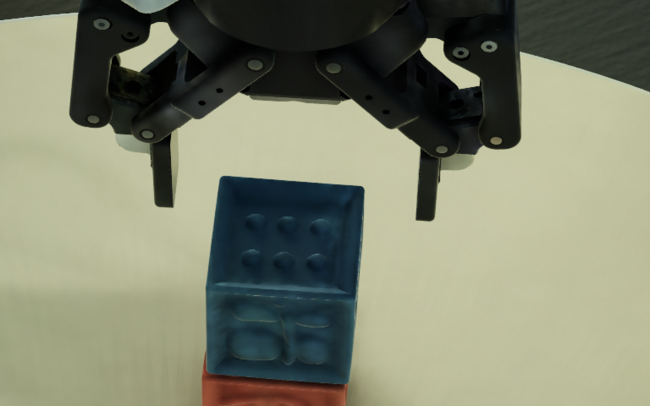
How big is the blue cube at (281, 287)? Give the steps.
True size ~ 7.5 cm
Opposite edges: (274, 378), (291, 181)
Size in the image = sqrt((291 - 274)**2 + (378 - 181)**2) = 198 px
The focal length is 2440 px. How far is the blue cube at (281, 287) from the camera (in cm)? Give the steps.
Depth = focal length * true size / size in the image = 2440 * 7.5 / 198 = 92.4 cm
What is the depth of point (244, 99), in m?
1.09
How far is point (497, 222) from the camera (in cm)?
105.0
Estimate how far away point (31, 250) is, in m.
1.03
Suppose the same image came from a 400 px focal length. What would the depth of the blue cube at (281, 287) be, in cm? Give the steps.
Depth = focal length * true size / size in the image = 400 * 7.5 / 198 = 15.2 cm
